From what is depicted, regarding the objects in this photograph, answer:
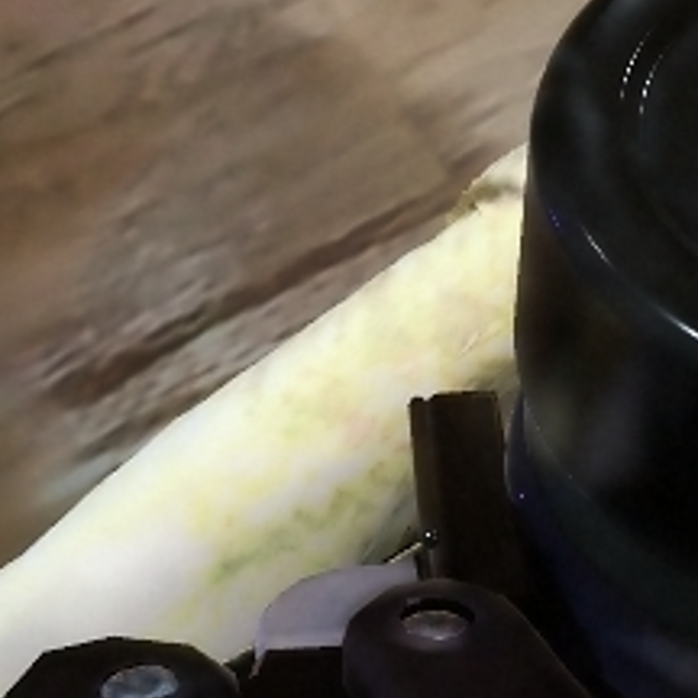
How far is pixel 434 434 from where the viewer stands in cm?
15.8

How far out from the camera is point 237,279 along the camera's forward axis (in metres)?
1.327

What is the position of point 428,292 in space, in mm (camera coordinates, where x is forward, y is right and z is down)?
(389, 16, -11)

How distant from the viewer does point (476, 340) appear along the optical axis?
0.395 m

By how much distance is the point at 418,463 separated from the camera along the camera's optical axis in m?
0.153

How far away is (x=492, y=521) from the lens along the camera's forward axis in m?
0.142

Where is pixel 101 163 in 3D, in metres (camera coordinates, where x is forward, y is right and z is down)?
(1.343, -0.167, -0.126)

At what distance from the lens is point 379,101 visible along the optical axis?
140.2 cm

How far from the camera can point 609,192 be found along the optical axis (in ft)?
0.378

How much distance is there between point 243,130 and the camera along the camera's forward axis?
1373 mm

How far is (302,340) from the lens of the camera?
0.385m

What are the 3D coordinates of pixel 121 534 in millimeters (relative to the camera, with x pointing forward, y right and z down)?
(359, -41, 34)
